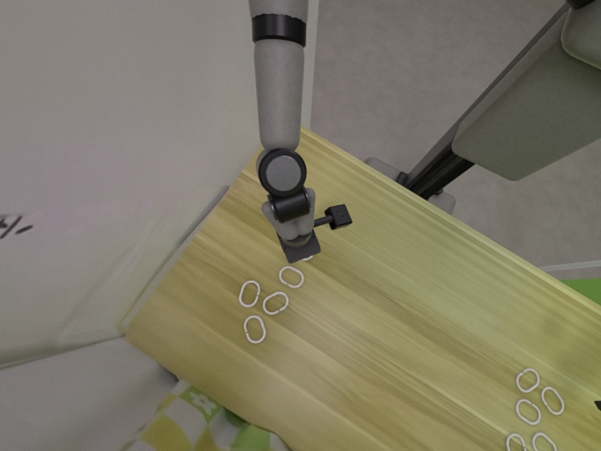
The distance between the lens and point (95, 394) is 39.5 cm.
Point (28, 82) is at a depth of 25.6 cm.
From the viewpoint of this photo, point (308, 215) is 44.2 cm away.
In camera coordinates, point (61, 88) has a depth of 27.7 cm.
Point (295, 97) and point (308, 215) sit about 17.6 cm from each other.
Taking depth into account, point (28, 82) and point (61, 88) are 2.4 cm apart.
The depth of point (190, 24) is 34.2 cm.
